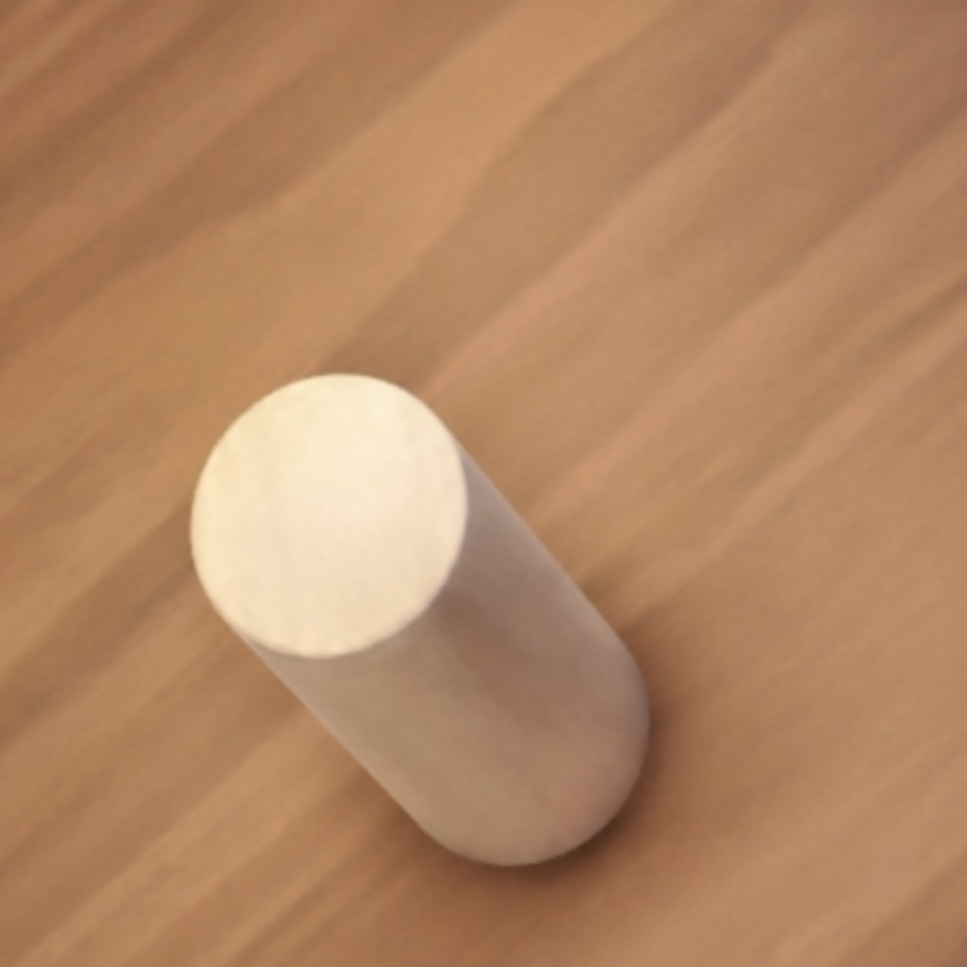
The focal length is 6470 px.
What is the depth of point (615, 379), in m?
0.745
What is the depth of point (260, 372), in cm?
76.1
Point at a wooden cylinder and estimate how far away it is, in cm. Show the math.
Position in the image: (351, 618)
Opposite edges: (316, 717), (526, 526)
Span in the image = sqrt((526 - 316)^2 + (717 - 526)^2) = 284 px
Real span: about 3.1 cm
Distance from the camera = focal length * real span / span in the image = 6470 * 3.1 / 284 = 70.6 cm
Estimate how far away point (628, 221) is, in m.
0.750
